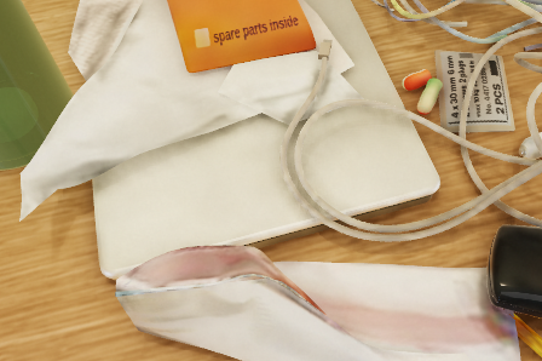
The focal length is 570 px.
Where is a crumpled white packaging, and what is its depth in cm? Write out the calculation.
Location: (461, 345)
Edges: (134, 324), (519, 359)
Apparent size = √((519 − 134)² + (359 − 324)²) = 387 px
Physical size ≈ 20.9 cm
Depth = focal length × physical size / apparent size = 570 × 20.9 / 387 = 30.8 cm
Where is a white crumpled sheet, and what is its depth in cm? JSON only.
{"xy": [120, 103], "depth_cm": 37.9}
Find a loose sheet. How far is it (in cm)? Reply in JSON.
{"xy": [290, 78], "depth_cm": 40.2}
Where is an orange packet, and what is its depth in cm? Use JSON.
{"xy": [225, 18], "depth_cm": 42.2}
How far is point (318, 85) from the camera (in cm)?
39.2
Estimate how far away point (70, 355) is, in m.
0.32
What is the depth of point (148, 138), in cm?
36.4
